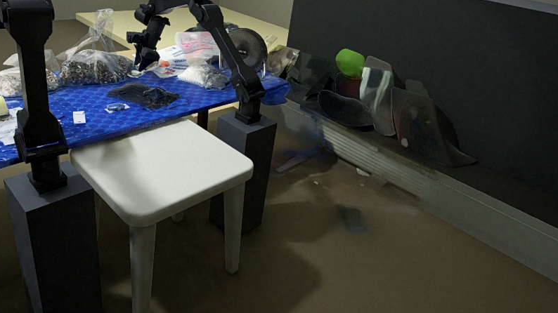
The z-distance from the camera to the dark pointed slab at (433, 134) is 1.69 metres.
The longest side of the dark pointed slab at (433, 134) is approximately 0.42 metres.
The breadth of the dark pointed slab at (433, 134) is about 0.23 metres.
